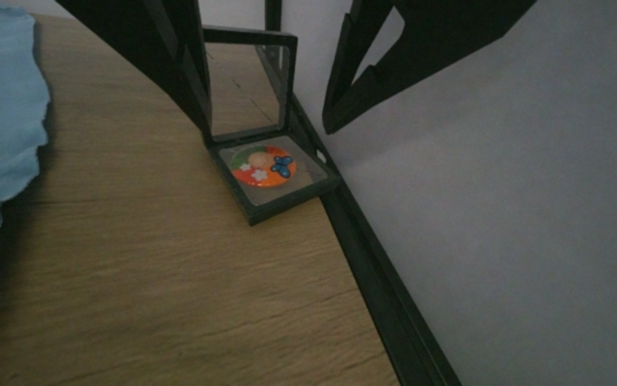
Let me know the depth of point (131, 289).
a: 8 centimeters
b: 5 centimeters

a

Calculate the distance from the orange brooch near (272, 170) to point (161, 93).
a: 5 centimeters
b: 17 centimeters
c: 3 centimeters
d: 9 centimeters

b

Work out how far the orange brooch near (272, 170) is from the camera's viewpoint.
a: 6 centimeters
b: 12 centimeters

b

Estimate how far from the lens point (496, 373) is.
a: 10 centimeters
b: 6 centimeters

a

Point (509, 223) closer than 5.2 centimeters to the lens?
a: No
b: Yes

a

farther from camera: point (161, 93) or point (330, 263)?
a: point (330, 263)
b: point (161, 93)

b

At what distance from the camera does point (504, 372) appear?
a: 18 centimeters
b: 10 centimeters
c: 34 centimeters

b

From the camera, how far is point (38, 261)?
a: 15 centimeters
b: 8 centimeters

b

